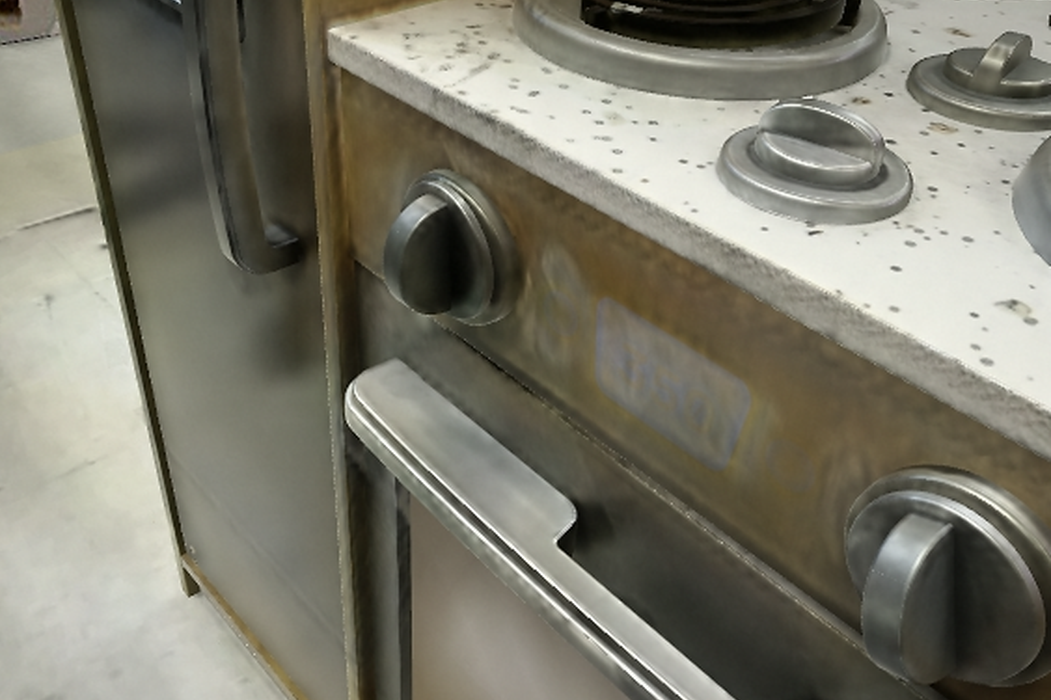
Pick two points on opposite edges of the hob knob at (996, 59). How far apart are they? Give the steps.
True size ≈ 1.8 cm
Endpoints: (996, 39), (996, 96)
Size in the image = 96 - 39 = 57 px
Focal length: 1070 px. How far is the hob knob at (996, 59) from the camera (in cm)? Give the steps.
Distance from the camera = focal length × true size / size in the image = 1070 × 1.8 / 57 = 33.8 cm
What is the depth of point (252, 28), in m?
0.443
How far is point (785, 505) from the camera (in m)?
0.304
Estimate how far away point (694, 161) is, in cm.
31.2
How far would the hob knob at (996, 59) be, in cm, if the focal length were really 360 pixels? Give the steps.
Distance from the camera = focal length × true size / size in the image = 360 × 1.8 / 57 = 11.4 cm
